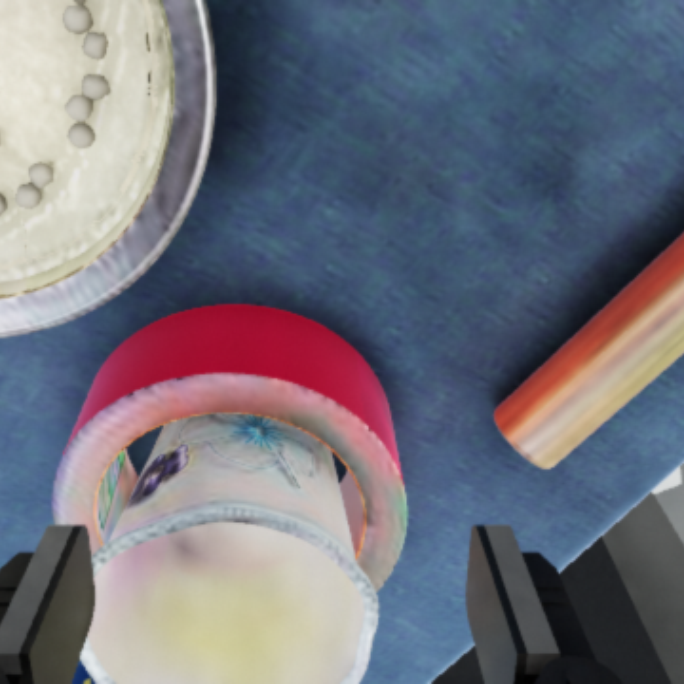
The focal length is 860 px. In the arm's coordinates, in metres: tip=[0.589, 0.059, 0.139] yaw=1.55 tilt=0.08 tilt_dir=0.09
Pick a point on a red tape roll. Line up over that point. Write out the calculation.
Red tape roll: at (287, 352)
Spot straight below the gripper: (284, 396)
Offset right in the image ~ 0.001 m
Offset up in the image ~ 0.004 m
Image right, in the arm's axes = (cos(yaw), sin(yaw)) = (cos(1.55), sin(1.55)) = (0.021, 1.000)
Image up, in the arm's axes = (-sin(yaw), cos(yaw)) = (-1.000, 0.021)
Move = offset right * image right + offset up * image up = 0.001 * (0.021, 1.000) + 0.004 * (-1.000, 0.021) = (-0.004, 0.001) m
Goal = tip + move = (0.589, 0.059) + (-0.004, 0.001) = (0.585, 0.060) m
Distance to move = sqrt((-0.004)**2 + 0.001**2) = 0.004 m
Lined up before moving (within 0.02 m)? 0.004 < 0.02, so yes
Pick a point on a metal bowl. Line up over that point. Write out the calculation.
Metal bowl: at (56, 280)
Spot straight below the gripper: (284, 396)
Offset right in the image ~ -0.058 m
Offset up in the image ~ 0.031 m
Image right, in the arm's axes = (cos(yaw), sin(yaw)) = (cos(1.55), sin(1.55)) = (0.021, 1.000)
Image up, in the arm's axes = (-sin(yaw), cos(yaw)) = (-1.000, 0.021)
Move = offset right * image right + offset up * image up = -0.058 * (0.021, 1.000) + 0.031 * (-1.000, 0.021) = (-0.032, -0.057) m
Goal = tip + move = (0.589, 0.059) + (-0.032, -0.057) = (0.557, 0.002) m
Distance to move = sqrt((-0.032)**2 + (-0.057)**2) = 0.065 m
Lined up before moving (within 0.02 m)? 0.065 >= 0.02, so no
